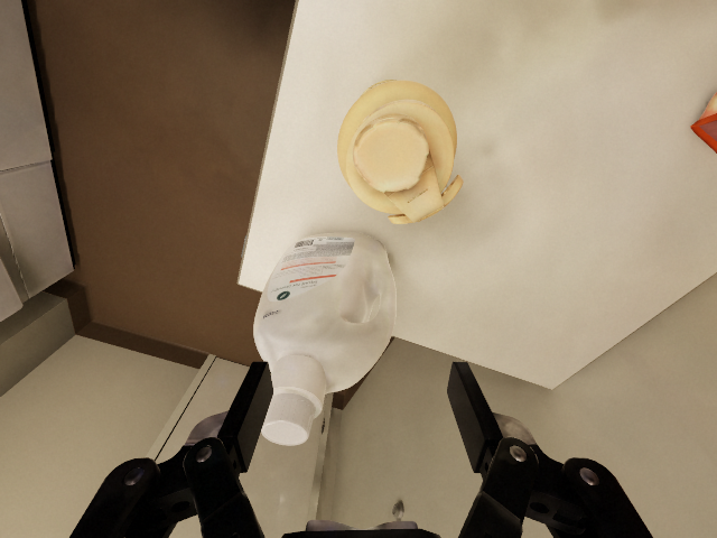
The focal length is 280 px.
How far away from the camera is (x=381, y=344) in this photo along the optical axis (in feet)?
0.999

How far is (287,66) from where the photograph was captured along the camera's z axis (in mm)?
347

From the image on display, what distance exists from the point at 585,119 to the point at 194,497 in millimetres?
510

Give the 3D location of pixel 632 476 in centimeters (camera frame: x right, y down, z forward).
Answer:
(47.5, 36.0, 48.6)

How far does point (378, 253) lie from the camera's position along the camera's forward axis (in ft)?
1.423

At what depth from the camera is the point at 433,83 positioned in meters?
0.349

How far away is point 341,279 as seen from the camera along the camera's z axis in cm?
34.9

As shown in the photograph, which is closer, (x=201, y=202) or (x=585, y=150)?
(x=585, y=150)

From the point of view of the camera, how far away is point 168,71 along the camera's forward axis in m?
1.141

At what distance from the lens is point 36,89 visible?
3.734 feet

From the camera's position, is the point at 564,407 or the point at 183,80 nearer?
the point at 564,407

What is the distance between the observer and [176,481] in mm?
88

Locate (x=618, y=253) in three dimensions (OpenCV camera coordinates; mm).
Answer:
(430, -25, 463)

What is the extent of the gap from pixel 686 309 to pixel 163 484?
0.763 meters

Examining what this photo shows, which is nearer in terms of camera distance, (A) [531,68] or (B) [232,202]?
(A) [531,68]

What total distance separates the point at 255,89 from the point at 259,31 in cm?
18.8

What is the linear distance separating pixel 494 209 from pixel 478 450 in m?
0.403
